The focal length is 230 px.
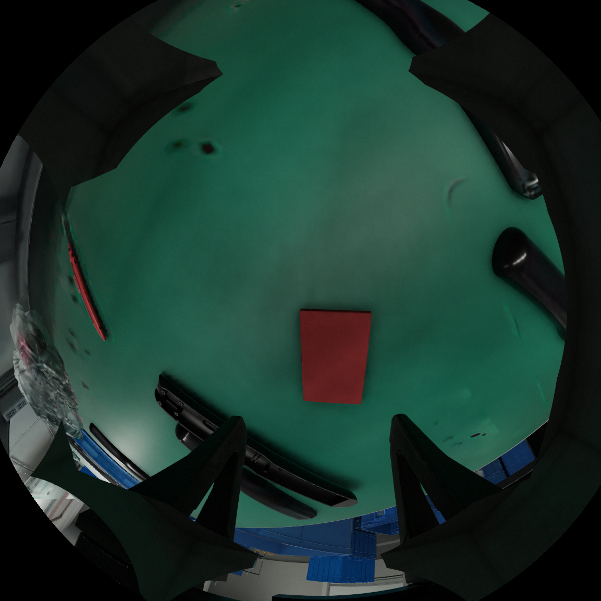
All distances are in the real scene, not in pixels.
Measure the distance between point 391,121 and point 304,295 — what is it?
10.9 centimetres

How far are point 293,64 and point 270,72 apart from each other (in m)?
0.014

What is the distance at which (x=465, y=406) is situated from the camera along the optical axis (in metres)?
0.137

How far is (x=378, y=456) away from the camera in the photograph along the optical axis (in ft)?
0.556

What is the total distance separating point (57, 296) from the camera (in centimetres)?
19.7

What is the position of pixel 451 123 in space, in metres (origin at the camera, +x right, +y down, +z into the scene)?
(0.080, -0.097, 0.082)

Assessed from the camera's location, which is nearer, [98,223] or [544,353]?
[544,353]

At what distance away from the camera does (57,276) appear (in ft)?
0.602

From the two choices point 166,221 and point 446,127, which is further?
point 166,221

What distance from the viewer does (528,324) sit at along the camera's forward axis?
0.107m

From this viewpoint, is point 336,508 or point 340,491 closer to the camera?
point 340,491

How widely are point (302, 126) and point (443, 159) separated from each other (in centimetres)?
7.6

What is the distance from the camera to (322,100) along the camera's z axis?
0.304 ft

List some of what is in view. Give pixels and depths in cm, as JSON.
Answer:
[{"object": "crumpled plastic bag", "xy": [63, 394], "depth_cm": 23.7}, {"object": "black handle", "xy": [551, 295], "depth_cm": 8.3}]

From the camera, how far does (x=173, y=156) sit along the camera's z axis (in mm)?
116

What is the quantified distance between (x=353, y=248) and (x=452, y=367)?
10.3 cm

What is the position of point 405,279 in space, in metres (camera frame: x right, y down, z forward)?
(0.057, -0.012, 0.117)

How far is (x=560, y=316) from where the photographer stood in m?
0.087
